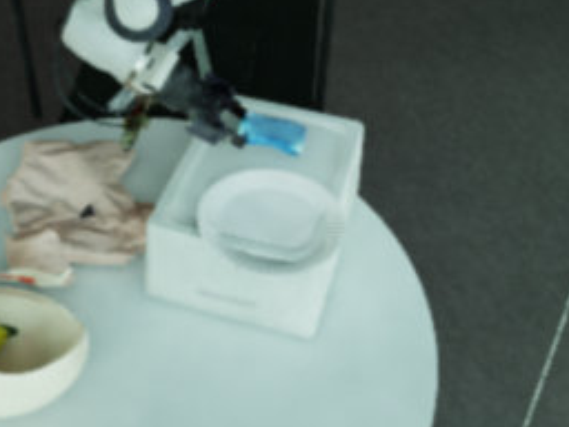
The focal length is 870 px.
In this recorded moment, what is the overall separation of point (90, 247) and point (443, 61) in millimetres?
2112

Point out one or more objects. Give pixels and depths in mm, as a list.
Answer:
- blue sponge (294, 143): 1446 mm
- white paper plate (290, 196): 1383 mm

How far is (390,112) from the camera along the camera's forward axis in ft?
9.876

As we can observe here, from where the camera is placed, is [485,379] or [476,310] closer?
[485,379]

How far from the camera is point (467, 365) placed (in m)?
2.299

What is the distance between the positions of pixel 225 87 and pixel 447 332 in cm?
116.5

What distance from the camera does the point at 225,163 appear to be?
1430 mm

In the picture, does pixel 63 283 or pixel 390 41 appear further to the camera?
pixel 390 41

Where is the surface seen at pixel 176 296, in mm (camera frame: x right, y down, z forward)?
(-175, 135, 1408)

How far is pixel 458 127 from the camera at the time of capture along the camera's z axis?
297.4 centimetres

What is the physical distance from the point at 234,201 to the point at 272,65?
31.56 inches

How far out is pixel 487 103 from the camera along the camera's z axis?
307.8cm

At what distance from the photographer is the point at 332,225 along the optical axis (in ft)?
4.387

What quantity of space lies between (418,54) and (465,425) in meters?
1.546

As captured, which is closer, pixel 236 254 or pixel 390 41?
pixel 236 254

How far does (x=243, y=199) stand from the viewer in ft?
4.502

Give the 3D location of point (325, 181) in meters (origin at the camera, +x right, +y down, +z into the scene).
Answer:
(0.065, -0.052, 1.416)

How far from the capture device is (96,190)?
1544 mm
